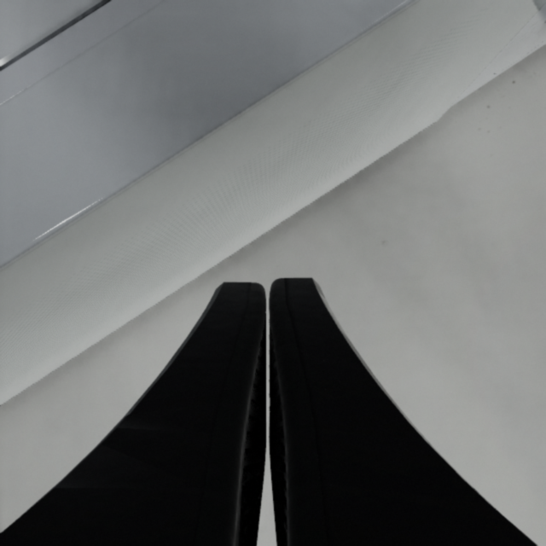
farther from camera (the point at x=205, y=134 vs the point at x=508, y=473) - the point at x=508, y=473
the point at x=539, y=244 distance from viewpoint - 377 mm
larger camera distance the point at x=195, y=545 or the point at x=502, y=116 - the point at x=502, y=116
distance camera to the point at x=468, y=251 - 377 mm
depth to the point at x=374, y=295 - 376 mm
